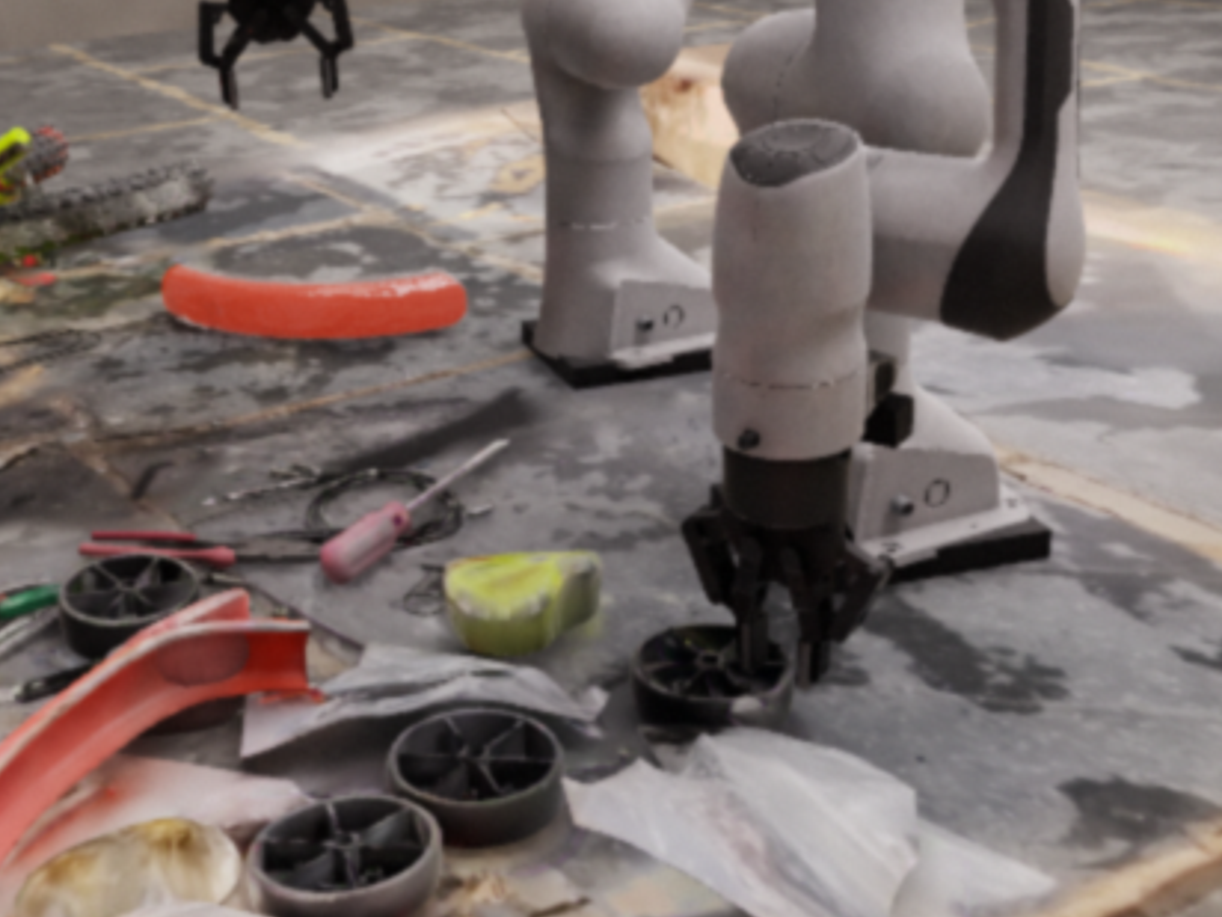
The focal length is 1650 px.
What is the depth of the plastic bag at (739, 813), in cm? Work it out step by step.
True size ≈ 15.6 cm
Opposite edges: (627, 768), (901, 878)
Size in the image = √((901 − 627)² + (878 − 768)²) = 295 px
Depth = focal length × true size ÷ size in the image = 1650 × 15.6 ÷ 295 = 87.3 cm
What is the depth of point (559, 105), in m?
1.67
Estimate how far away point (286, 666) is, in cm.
110.7
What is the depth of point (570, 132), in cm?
165.2
